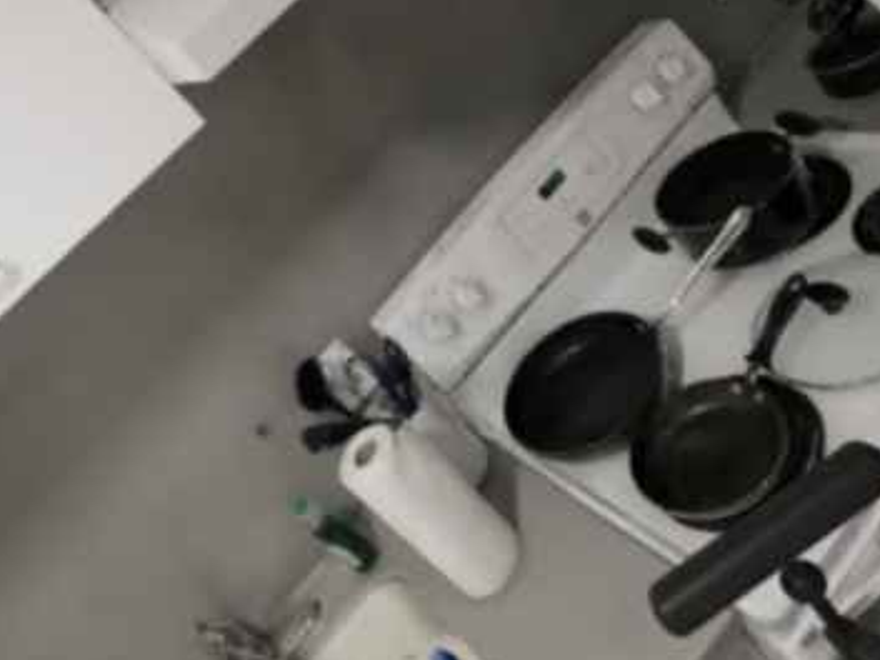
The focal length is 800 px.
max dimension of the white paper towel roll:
0.29 m
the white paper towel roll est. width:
0.11 m
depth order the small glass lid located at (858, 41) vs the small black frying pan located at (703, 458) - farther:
the small glass lid
